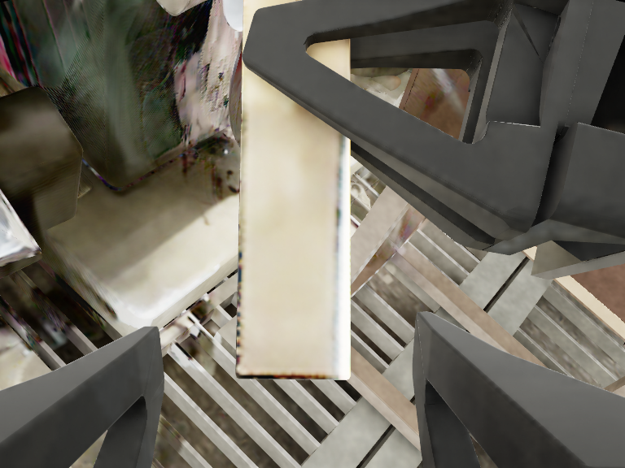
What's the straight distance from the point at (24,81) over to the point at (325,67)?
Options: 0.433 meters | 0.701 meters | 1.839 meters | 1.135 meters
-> 0.701 meters
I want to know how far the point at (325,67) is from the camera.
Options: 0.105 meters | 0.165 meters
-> 0.165 meters
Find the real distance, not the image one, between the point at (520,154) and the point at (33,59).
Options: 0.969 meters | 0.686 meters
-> 0.686 meters
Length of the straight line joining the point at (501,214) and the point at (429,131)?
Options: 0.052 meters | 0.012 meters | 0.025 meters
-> 0.025 meters
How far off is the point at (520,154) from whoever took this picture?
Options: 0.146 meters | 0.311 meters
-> 0.146 meters
